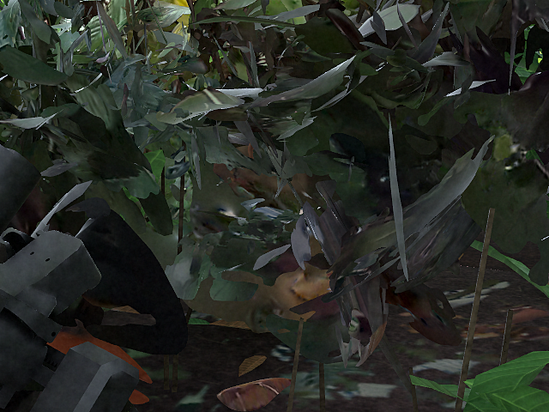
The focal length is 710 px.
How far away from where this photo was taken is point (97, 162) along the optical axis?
80.1 centimetres

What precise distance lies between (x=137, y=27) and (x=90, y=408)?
0.80 metres

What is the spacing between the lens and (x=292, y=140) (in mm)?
756

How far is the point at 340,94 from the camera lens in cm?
76.1

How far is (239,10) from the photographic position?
91.3 centimetres

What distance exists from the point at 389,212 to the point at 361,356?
0.16 m

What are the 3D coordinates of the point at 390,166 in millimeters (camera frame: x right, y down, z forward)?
(99, -34, 603)

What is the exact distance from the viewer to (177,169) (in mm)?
863

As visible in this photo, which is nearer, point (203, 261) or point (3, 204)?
point (3, 204)

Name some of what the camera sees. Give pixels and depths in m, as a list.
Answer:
- dead brown leaf (248,394): 1.007 m

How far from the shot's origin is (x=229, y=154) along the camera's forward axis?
2.714ft

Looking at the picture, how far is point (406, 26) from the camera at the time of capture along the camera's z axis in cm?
70.6

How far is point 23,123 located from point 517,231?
51.0cm

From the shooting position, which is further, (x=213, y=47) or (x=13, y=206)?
(x=213, y=47)

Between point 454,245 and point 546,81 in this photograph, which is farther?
point 454,245

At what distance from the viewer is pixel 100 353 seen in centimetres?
42.5

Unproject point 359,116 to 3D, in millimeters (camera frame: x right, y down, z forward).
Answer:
(92, -97, 767)

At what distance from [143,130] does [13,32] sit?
266 millimetres
